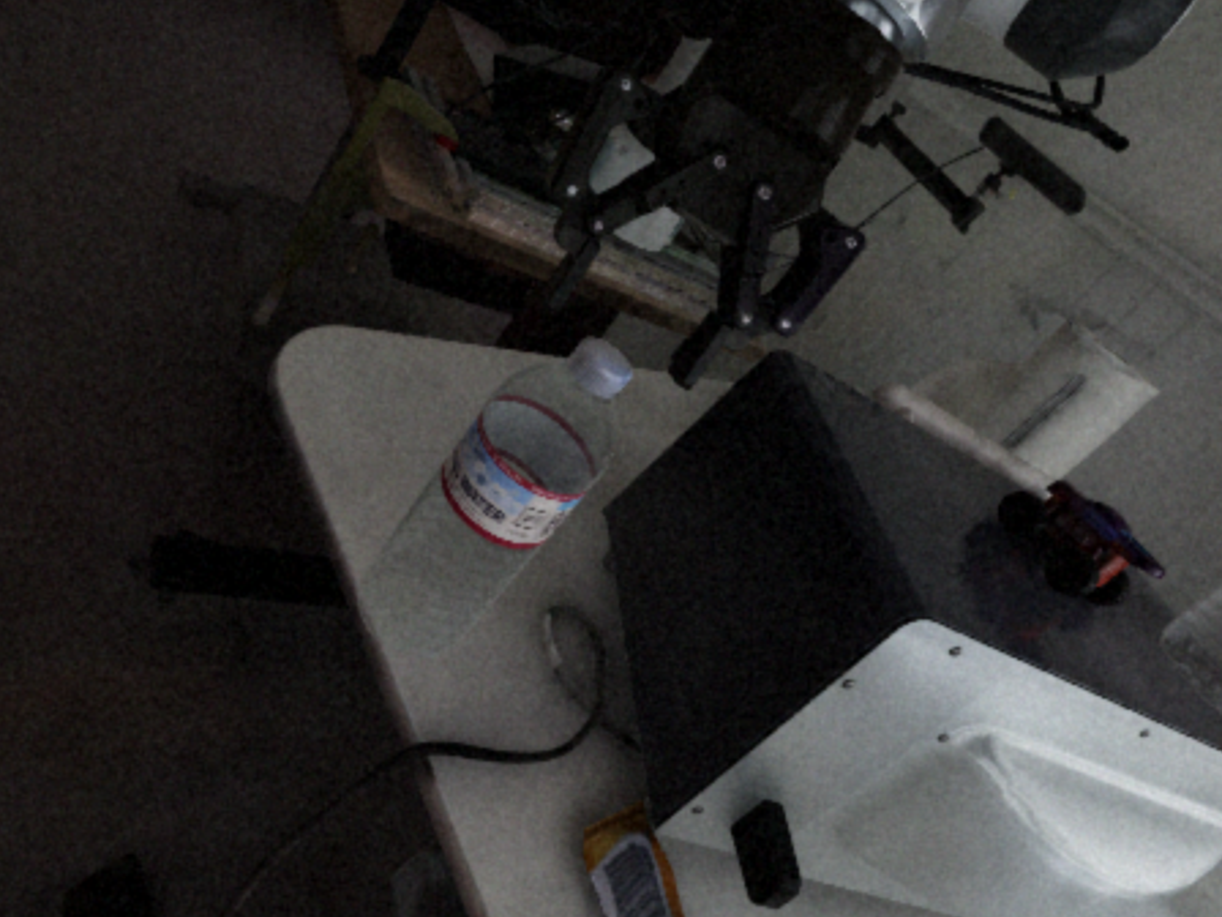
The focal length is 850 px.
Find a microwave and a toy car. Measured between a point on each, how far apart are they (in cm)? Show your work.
Microwave: at (778, 604), depth ≈ 41.2 cm
Toy car: at (1086, 547), depth ≈ 47.8 cm
Gap across the image ≈ 18.7 cm
Depth gap = 47.8 - 41.2 = 6.6 cm
Total distance = sqrt(gap across the image^2 + depth gap^2) = sqrt(18.7^2 + 6.6^2) = 19.8 cm
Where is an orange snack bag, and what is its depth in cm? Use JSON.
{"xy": [656, 910], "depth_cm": 39.2}
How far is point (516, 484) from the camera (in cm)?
37.8
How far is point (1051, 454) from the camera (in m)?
1.016
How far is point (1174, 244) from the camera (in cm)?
163.3
